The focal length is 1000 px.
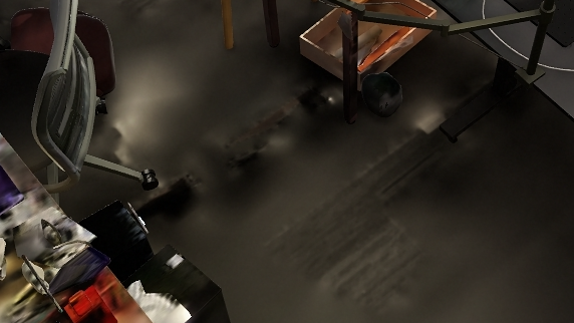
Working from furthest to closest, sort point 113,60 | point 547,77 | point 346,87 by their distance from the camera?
point 113,60 → point 346,87 → point 547,77

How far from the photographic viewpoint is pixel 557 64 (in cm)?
300.4

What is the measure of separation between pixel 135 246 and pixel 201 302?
1.040 ft

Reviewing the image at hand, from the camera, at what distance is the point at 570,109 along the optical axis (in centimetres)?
292.3

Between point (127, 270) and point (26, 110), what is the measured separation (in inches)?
25.35

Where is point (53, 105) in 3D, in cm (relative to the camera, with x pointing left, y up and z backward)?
(72.7, 17.4, -310.0)

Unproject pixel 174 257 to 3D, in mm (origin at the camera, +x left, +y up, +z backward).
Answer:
(348, -295, -3077)

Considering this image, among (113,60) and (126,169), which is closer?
(126,169)

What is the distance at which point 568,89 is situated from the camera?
2.958 m

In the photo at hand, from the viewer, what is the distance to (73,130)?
325.3 centimetres

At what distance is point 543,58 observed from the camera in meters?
3.017

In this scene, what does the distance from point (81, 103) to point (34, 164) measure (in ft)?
0.830

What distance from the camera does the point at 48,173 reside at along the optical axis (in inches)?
143.25

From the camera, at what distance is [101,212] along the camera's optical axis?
10.570ft

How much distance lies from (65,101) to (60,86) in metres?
0.074

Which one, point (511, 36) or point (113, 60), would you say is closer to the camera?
point (511, 36)

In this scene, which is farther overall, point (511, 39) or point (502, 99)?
point (502, 99)

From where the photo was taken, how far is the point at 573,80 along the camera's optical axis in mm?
2972

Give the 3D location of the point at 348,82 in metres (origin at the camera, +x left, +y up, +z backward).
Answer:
(-0.222, 0.283, -3.606)

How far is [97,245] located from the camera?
3.163 metres

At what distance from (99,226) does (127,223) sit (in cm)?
9.1

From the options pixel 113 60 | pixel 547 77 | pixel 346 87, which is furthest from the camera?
pixel 113 60

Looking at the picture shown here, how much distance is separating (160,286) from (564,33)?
1.442 metres
